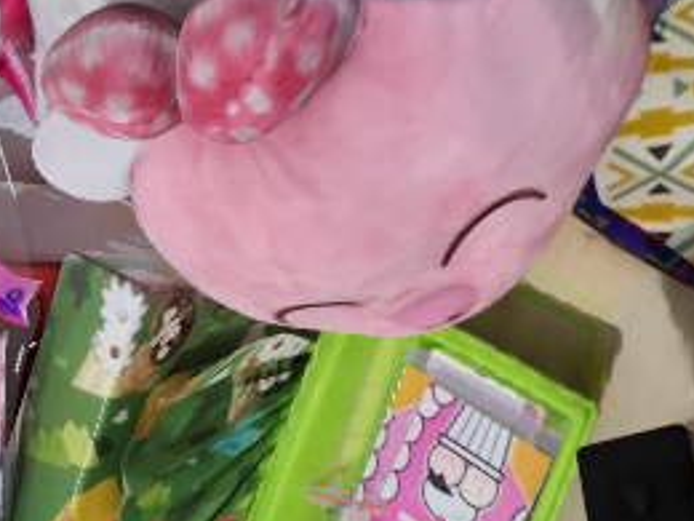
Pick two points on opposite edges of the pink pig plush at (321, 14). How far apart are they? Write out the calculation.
True size ≈ 28.5 cm
Endpoints: (0, 14), (645, 14)
Apparent size = 645 - 0 = 645 px
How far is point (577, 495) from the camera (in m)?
0.55
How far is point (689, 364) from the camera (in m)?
0.52
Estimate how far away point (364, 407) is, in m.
0.61
